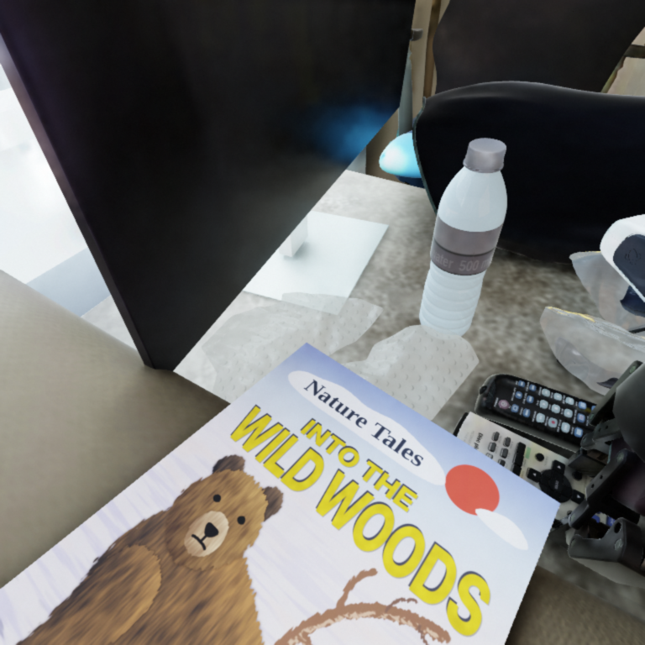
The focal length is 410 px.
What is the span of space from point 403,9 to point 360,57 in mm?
150

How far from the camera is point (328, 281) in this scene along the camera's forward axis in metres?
0.506

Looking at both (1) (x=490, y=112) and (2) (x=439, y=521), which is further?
(1) (x=490, y=112)

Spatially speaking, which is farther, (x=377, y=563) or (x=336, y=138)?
(x=336, y=138)

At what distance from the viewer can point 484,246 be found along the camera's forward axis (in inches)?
13.57

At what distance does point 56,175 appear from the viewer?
0.571ft

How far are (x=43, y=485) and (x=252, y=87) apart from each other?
25.7cm

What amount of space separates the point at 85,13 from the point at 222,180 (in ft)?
0.398

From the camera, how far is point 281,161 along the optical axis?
34.1cm

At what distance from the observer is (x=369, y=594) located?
0.510 feet

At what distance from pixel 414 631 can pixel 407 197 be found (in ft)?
1.927

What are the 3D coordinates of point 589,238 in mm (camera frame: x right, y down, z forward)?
(302, -94, 464)

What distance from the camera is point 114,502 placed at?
176 millimetres

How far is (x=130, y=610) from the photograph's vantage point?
0.148 meters

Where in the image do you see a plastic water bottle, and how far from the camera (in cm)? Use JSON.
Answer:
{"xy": [454, 238], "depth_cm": 34.4}

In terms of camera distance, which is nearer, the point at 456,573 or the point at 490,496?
the point at 456,573

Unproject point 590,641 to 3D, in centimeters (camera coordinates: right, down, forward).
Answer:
(10.2, 12.1, 15.6)

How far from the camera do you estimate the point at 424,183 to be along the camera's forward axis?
47.6 centimetres
